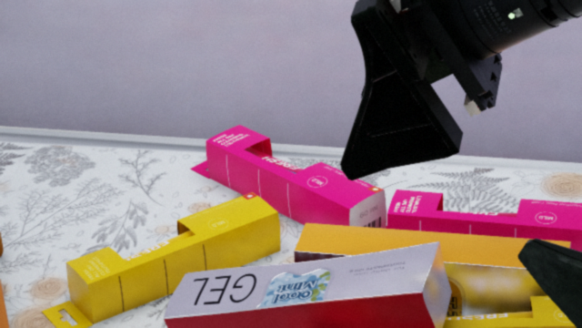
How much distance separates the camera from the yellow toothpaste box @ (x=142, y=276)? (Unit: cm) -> 116.2 cm or so.
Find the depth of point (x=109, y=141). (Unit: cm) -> Approximately 138.3 cm.
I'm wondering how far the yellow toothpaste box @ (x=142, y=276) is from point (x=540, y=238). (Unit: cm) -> Close to 27.8 cm.
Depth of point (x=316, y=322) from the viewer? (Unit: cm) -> The depth is 106.5 cm.
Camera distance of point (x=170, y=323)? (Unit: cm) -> I'd estimate 109.6 cm.
